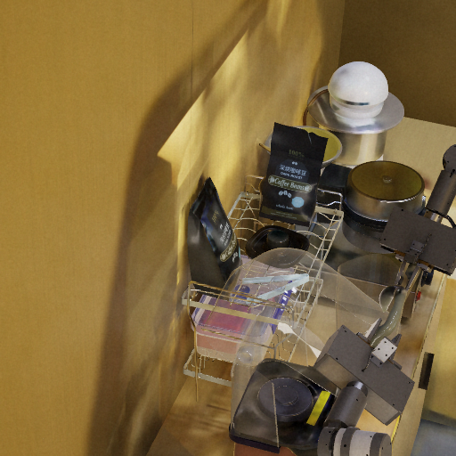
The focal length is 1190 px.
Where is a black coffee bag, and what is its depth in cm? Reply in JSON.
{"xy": [298, 173], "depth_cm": 256.2}
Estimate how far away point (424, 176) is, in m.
3.29
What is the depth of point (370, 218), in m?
2.69
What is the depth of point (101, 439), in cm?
212.9
